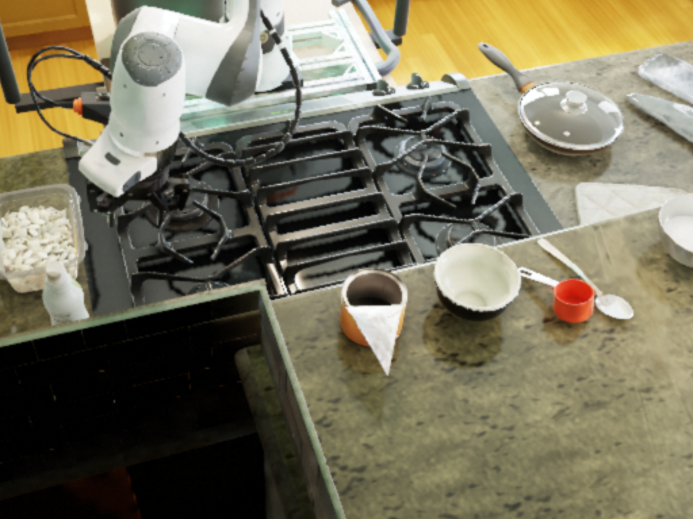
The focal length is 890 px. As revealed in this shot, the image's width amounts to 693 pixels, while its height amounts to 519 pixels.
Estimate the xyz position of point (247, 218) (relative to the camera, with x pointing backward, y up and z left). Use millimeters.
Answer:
(-1487, 69, 167)

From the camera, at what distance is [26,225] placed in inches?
56.16

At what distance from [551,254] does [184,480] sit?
2.177 feet

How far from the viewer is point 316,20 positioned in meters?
2.072

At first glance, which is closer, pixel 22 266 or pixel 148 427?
pixel 148 427

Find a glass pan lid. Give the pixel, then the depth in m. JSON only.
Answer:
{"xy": [592, 120], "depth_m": 1.639}

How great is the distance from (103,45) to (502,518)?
1427 mm

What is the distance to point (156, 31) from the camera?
1.041 meters

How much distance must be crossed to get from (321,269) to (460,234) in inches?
9.47

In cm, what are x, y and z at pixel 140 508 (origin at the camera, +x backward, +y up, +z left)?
(-141.7, -39.7, 32.8)

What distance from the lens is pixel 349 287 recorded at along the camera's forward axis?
115.8cm

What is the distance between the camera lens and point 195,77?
1.100m

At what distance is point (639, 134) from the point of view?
171.5 centimetres

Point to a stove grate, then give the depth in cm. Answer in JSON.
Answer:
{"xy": [305, 207], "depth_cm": 146.0}

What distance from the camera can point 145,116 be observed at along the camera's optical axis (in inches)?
41.04

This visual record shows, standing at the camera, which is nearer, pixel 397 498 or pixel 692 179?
pixel 397 498

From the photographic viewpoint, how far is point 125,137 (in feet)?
3.563

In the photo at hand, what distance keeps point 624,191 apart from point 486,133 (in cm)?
27.9

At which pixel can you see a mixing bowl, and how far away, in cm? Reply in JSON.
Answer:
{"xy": [689, 222], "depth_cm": 128.3}

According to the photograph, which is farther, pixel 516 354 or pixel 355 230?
pixel 355 230
